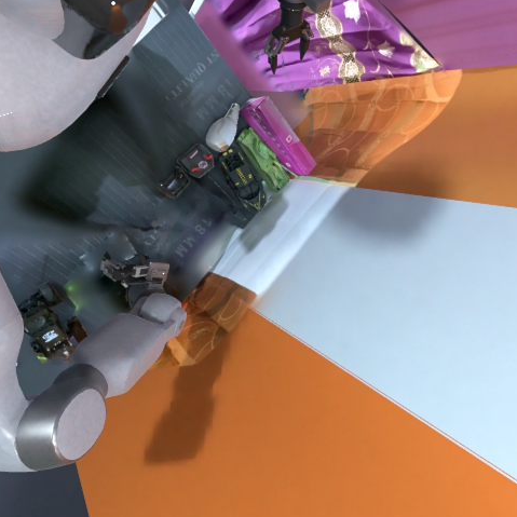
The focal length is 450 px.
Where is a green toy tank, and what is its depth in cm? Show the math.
Location: (264, 155)
Opposite edges: (239, 135), (285, 184)
Span in the image = √((285 - 239)² + (184 - 135)²) = 67 px
Actual span ≈ 20.9 cm
Depth = focal length · actual span / span in the image = 450 · 20.9 / 67 = 140.4 cm
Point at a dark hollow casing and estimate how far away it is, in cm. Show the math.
Location: (181, 182)
Opposite edges: (166, 194), (185, 173)
Span in the image = √((185 - 166)² + (194 - 173)²) = 28 px
Actual span ≈ 7.8 cm
Depth = focal length · actual span / span in the image = 450 · 7.8 / 28 = 125.4 cm
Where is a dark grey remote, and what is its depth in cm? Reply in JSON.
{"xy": [203, 160], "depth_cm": 126.6}
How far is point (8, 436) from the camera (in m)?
0.530
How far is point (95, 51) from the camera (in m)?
0.339
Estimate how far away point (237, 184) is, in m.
1.315
